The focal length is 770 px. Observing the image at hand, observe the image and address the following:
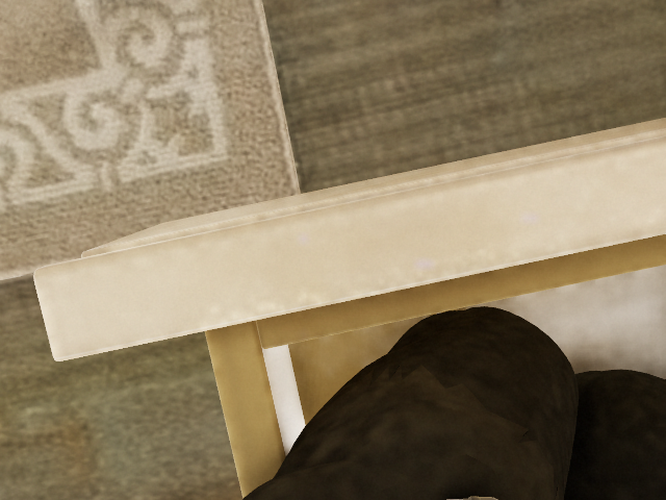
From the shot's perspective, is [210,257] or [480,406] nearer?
[210,257]

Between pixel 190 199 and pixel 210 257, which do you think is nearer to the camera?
pixel 210 257

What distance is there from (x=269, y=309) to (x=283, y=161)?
656 millimetres

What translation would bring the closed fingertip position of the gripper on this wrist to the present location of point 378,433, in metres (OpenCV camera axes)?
(-0.018, -0.020, 0.010)

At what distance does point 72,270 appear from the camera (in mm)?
155

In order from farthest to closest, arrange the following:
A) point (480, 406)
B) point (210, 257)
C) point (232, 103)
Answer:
point (232, 103)
point (480, 406)
point (210, 257)

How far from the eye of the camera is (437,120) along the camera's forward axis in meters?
0.810

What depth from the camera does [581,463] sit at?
230 millimetres

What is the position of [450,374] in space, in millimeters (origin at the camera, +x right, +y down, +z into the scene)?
(29, 31, 194)

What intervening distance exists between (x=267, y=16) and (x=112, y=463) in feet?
1.656

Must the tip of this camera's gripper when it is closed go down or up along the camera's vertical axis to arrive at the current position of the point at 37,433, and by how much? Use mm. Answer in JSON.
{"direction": "down", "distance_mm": 138}

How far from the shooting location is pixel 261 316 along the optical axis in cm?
15.7

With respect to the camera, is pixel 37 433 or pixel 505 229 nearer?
pixel 505 229

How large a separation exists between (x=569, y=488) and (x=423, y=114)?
2.024 feet

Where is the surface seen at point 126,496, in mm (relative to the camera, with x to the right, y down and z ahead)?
(-226, 269, 846)

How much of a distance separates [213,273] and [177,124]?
2.193 ft

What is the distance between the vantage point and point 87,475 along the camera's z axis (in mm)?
842

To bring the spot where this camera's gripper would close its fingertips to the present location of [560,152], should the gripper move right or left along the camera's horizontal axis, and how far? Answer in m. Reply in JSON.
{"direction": "right", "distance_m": 0.028}

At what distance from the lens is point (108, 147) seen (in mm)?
797

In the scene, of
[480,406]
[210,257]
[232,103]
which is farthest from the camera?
[232,103]

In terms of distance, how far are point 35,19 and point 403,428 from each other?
73.9 centimetres

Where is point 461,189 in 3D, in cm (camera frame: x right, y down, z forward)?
(2.6, -1.2, 15.5)

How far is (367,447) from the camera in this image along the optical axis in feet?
0.550

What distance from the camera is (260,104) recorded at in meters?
0.796

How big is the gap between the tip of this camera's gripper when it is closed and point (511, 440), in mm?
29

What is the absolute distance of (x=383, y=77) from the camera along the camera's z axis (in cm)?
80.3

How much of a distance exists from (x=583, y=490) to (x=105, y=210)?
664 millimetres
